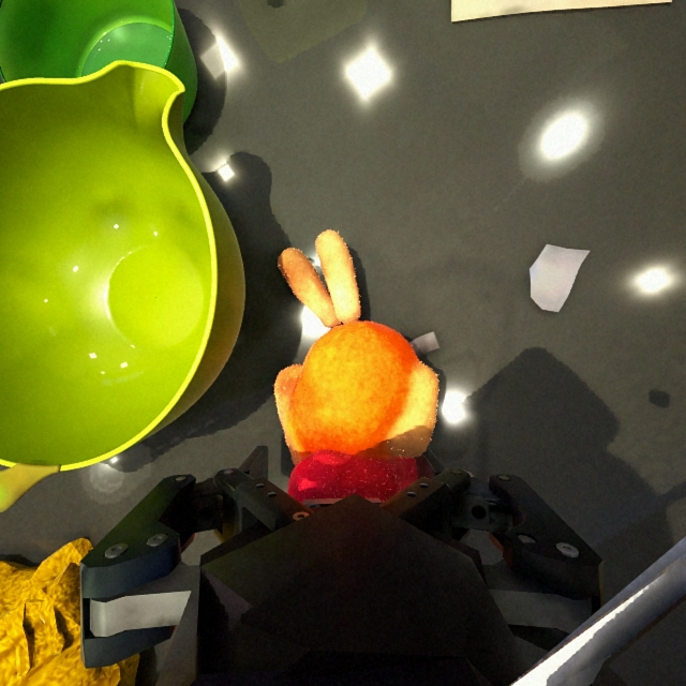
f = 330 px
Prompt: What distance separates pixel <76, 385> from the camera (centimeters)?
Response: 22.3

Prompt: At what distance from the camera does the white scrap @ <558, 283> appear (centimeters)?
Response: 21.0

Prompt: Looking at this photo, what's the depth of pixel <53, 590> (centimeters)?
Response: 22.1

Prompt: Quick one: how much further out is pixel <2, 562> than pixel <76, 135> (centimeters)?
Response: 6.5

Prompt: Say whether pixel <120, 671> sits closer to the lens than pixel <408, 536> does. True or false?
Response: false

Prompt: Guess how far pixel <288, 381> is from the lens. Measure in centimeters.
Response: 19.4

